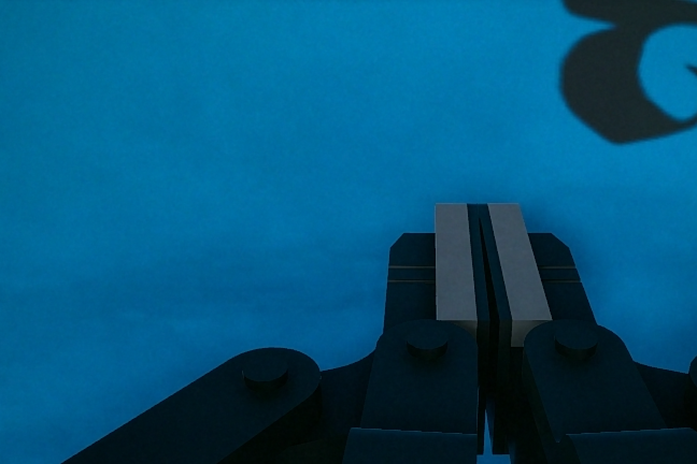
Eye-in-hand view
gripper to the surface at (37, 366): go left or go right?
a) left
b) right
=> a
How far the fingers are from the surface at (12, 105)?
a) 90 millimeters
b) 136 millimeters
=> a
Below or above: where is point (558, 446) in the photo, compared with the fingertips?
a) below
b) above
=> a
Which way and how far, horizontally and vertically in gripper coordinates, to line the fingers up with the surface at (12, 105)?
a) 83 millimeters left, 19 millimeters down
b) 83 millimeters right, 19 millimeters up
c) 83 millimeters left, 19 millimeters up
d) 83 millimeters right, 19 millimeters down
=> c
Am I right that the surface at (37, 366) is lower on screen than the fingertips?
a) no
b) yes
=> b
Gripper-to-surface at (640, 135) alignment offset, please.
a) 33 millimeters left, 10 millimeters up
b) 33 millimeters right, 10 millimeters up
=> b
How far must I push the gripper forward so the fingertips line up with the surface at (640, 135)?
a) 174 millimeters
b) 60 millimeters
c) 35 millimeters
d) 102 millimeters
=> c
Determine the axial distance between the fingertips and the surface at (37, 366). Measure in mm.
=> 16 millimeters
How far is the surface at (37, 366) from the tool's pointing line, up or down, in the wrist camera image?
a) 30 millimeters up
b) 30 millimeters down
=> b
